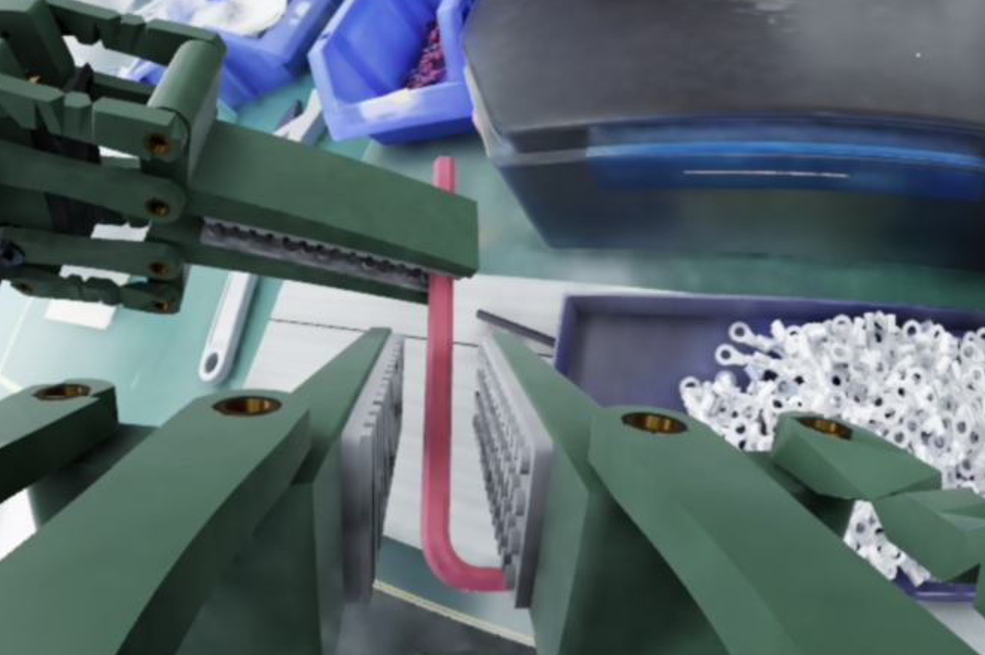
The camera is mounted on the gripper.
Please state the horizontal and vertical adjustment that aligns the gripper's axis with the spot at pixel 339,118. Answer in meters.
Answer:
0.069 m left; 0.122 m up
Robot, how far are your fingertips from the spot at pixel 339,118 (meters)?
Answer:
0.307 m
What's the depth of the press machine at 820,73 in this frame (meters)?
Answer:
0.154 m
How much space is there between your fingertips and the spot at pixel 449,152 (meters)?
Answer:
0.285 m
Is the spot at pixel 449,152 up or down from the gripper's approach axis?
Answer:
up
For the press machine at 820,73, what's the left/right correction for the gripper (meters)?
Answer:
0.145 m right
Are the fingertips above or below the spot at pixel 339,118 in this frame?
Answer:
below
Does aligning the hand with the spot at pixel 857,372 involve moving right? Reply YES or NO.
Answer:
YES
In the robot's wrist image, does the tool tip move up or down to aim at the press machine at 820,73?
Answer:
up
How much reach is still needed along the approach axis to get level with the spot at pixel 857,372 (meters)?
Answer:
0.031 m
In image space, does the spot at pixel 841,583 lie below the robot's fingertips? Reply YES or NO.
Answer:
YES
